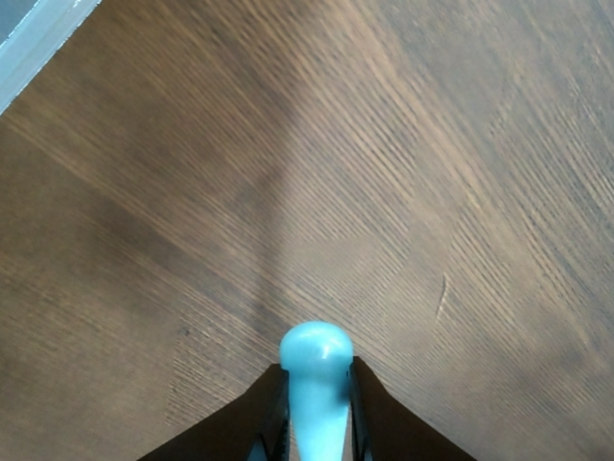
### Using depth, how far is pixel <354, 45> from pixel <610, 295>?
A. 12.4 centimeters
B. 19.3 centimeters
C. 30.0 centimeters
B. 19.3 centimeters

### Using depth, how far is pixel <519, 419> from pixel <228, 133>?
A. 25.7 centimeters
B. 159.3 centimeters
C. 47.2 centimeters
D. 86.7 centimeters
A. 25.7 centimeters

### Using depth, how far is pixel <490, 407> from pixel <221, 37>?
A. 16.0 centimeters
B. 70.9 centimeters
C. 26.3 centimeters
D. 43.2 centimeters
C. 26.3 centimeters

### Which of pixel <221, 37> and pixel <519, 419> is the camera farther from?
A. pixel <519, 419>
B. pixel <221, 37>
A. pixel <519, 419>

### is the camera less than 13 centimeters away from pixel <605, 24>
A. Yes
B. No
B. No

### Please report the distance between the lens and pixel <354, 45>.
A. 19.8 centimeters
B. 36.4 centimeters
A. 19.8 centimeters

